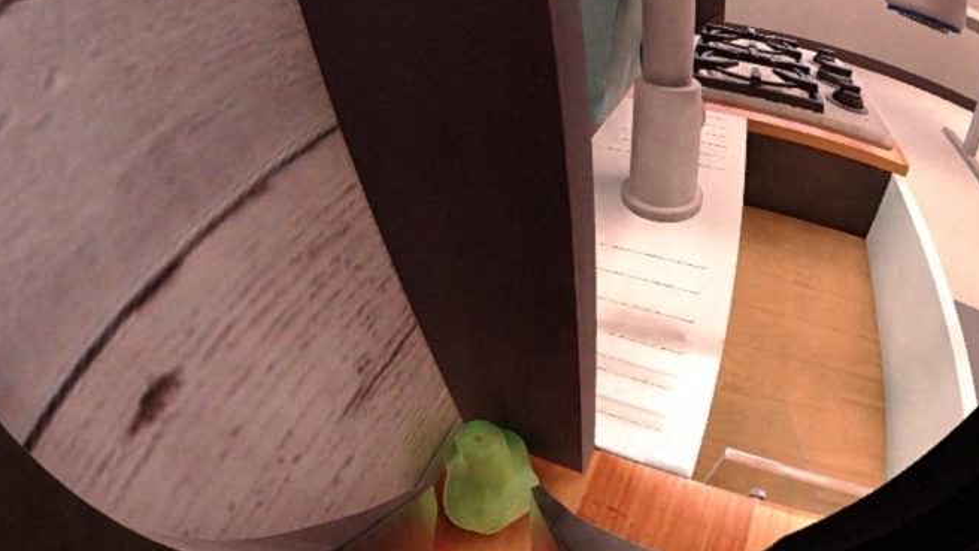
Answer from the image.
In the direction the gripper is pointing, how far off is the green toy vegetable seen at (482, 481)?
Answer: The fingertips would come level with the green toy vegetable seen at (482, 481) after a forward move of 0.6 centimetres.
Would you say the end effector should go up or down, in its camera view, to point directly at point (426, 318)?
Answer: To line up on point (426, 318), the camera view shows the gripper should go up.
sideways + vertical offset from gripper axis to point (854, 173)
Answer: Before approaching point (854, 173), the arm must first move 31.3 centimetres to the right and 6.7 centimetres up.
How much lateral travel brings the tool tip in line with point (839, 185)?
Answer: Relative to the jaws, the side-to-side position of point (839, 185) is 30.6 centimetres to the right.
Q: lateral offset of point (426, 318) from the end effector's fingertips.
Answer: The left-right offset of point (426, 318) with respect to the end effector is 1.4 centimetres to the left.
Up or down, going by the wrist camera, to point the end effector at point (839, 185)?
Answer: Judging by the wrist camera, the tool tip reaches alignment with point (839, 185) by moving up.
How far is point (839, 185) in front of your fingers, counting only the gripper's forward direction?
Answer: Ignoring sideways offset, point (839, 185) is ahead of the fingertips along the gripper's axis by 24.7 centimetres.
